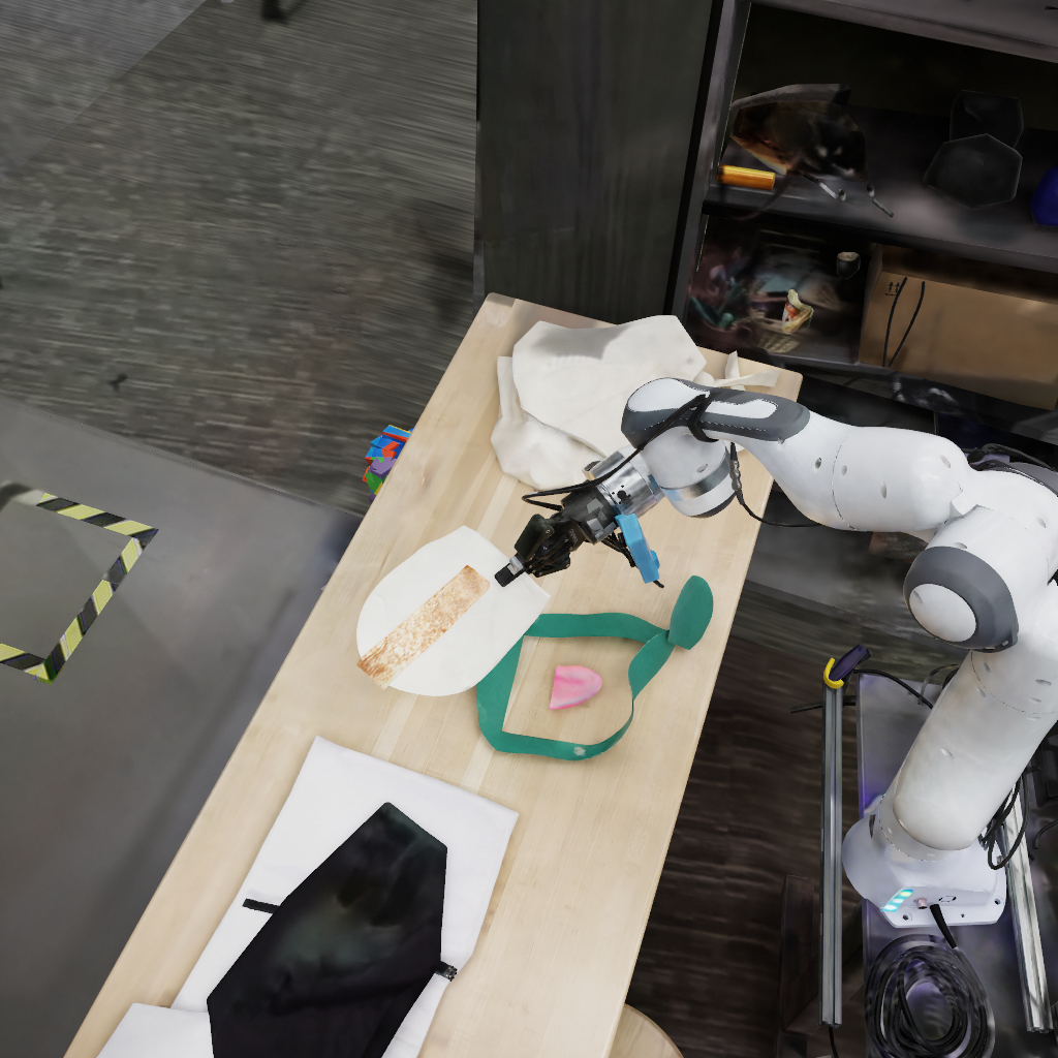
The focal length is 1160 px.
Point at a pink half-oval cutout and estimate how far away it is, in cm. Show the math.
Pixel: (568, 686)
Edge pixels: (553, 687), (601, 687)
Size in pixels = 601 − 553 = 48 px
True size ≈ 6.9 cm
Depth = focal length × true size / size in pixels = 1160 × 6.9 / 48 = 166.8 cm
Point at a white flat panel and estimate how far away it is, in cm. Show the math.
Pixel: (436, 625)
Edge pixels: (379, 686), (503, 553)
Size in pixels = √((503 − 379)² + (686 − 553)²) = 182 px
True size ≈ 23.4 cm
Depth = focal length × true size / size in pixels = 1160 × 23.4 / 182 = 149.1 cm
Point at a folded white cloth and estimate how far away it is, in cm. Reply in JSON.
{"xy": [339, 806], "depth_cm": 152.6}
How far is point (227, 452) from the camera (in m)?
3.265
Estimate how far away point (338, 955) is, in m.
1.397
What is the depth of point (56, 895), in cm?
247.2
